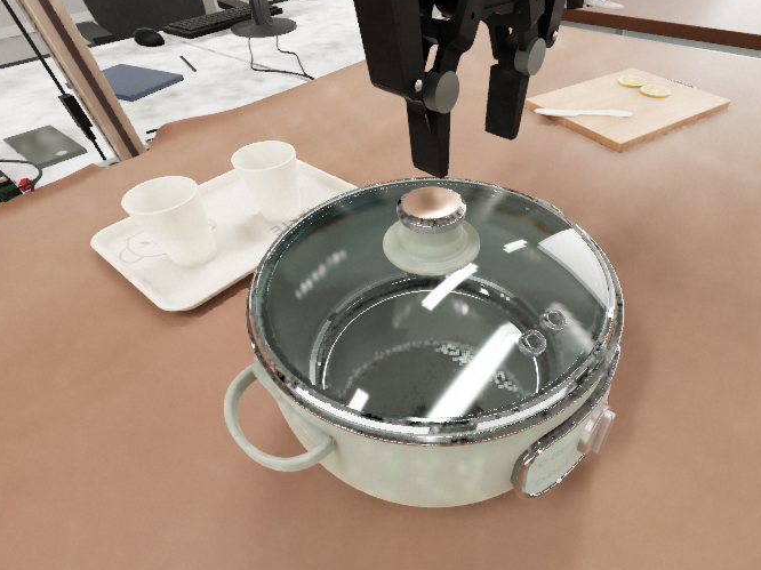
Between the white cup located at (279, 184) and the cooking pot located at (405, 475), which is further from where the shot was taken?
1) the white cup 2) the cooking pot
1

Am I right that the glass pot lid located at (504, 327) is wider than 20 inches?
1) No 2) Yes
1

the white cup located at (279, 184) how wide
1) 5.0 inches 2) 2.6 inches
2

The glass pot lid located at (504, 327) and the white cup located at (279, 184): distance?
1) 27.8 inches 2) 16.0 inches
2

